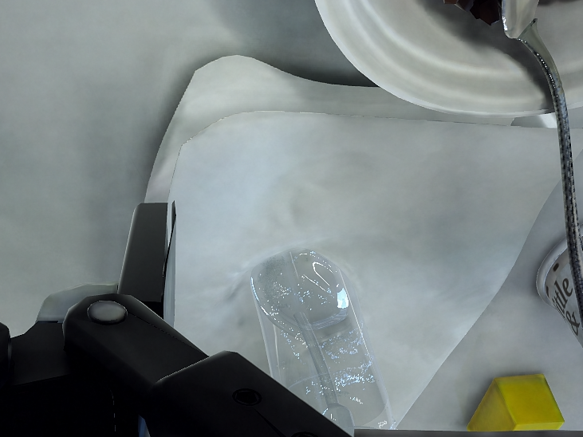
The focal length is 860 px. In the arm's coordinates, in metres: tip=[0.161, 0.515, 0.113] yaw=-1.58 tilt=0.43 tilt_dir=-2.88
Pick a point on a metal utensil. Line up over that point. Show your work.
Metal utensil: pixel (517, 13)
Spot straight below the gripper: above the picture
Error right in the picture ≈ 0.072 m
Error up in the picture ≈ -0.020 m
Picture right, in the arm's axes = (cos(yaw), sin(yaw)) = (cos(-1.58), sin(-1.58)) = (-0.009, -1.000)
Picture up, in the arm's axes = (-sin(yaw), cos(yaw)) = (1.000, -0.009)
Move = error right × picture right + error up × picture up = 0.072 × (-0.009, -1.000) + (-0.020) × (1.000, -0.009) = (-0.021, -0.072) m
Target = tip + move = (0.161, 0.515) + (-0.021, -0.072) = (0.140, 0.443) m
Distance to move = √((-0.021)² + (-0.072)²) = 0.075 m
Lined up to begin with (within 0.02 m)? 0.075 ≥ 0.02, so no
